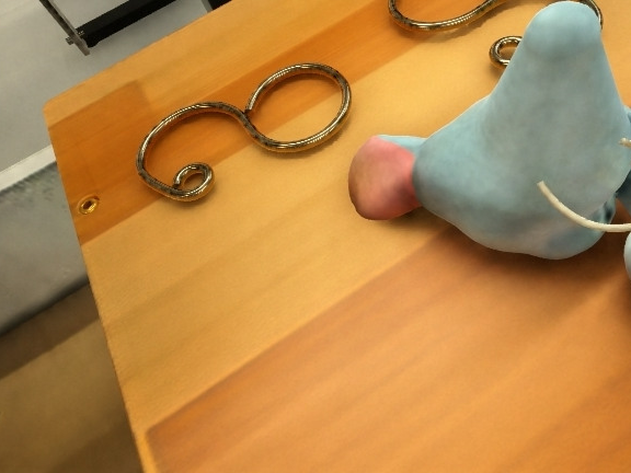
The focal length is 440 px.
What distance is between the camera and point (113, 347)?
0.11 metres

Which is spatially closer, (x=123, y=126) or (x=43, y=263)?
(x=123, y=126)

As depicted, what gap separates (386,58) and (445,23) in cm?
2.1

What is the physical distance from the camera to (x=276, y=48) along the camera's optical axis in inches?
6.20

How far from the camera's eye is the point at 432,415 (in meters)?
0.09

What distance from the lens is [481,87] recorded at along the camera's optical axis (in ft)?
0.41

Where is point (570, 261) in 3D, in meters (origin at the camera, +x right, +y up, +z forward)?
(0.056, -0.005, 0.092)

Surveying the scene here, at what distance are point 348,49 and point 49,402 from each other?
20.4 cm

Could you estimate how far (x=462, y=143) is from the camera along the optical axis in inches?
3.20

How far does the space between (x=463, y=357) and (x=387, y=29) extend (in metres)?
0.11

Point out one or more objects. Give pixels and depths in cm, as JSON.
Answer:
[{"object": "metal hook", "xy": [336, 122], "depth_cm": 12.7}]

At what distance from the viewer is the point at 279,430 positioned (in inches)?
3.64

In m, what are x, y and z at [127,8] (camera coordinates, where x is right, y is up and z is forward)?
(-0.529, 0.650, 1.313)

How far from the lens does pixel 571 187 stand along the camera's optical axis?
71 millimetres

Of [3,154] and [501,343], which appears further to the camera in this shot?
[3,154]

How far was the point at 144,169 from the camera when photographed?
0.14 meters

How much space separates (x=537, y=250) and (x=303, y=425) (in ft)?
0.20

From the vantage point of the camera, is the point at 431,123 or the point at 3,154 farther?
the point at 3,154
